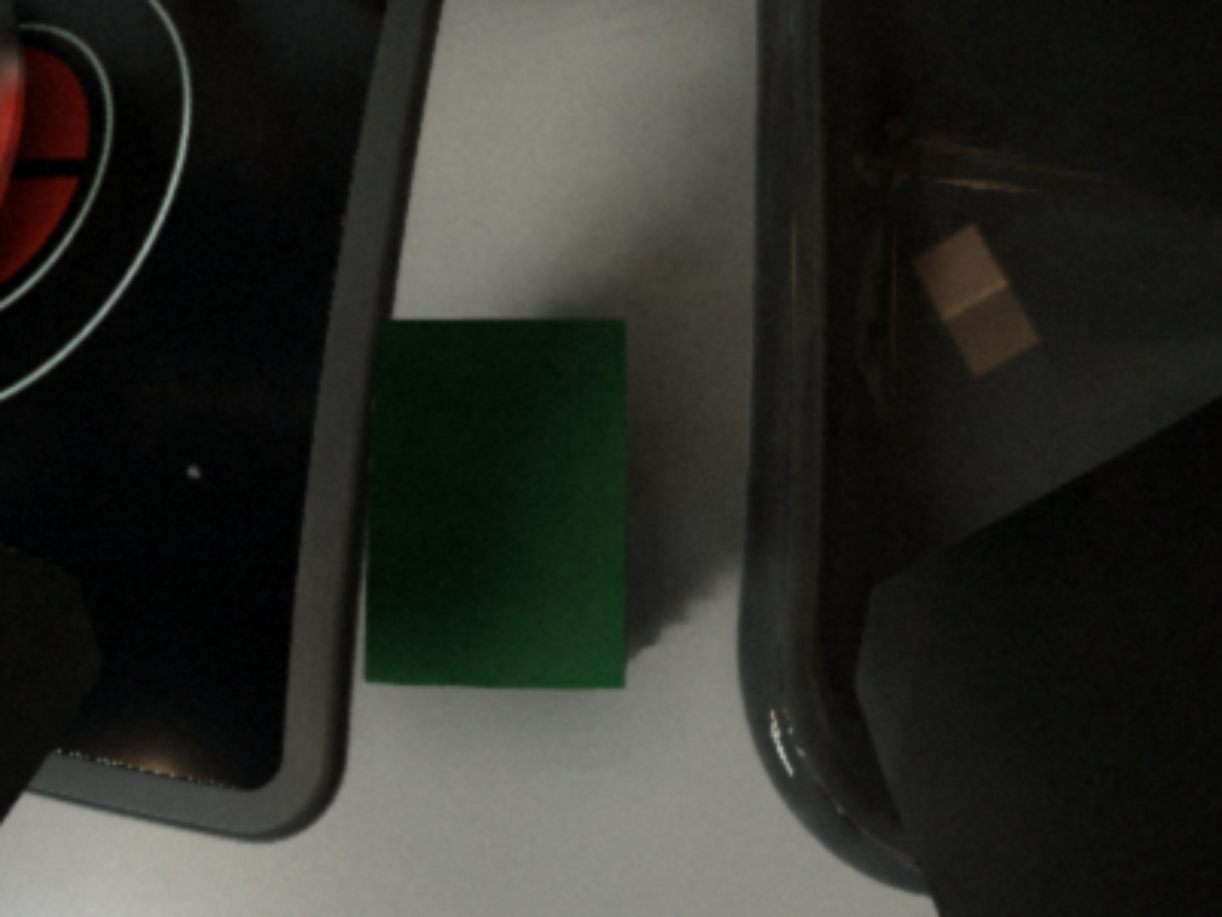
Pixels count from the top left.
How wide is the green block from the gripper's point of view?
Answer:
Approx. 2.7 cm
Let me know the length of the green block.
Answer:
Approx. 3.8 cm
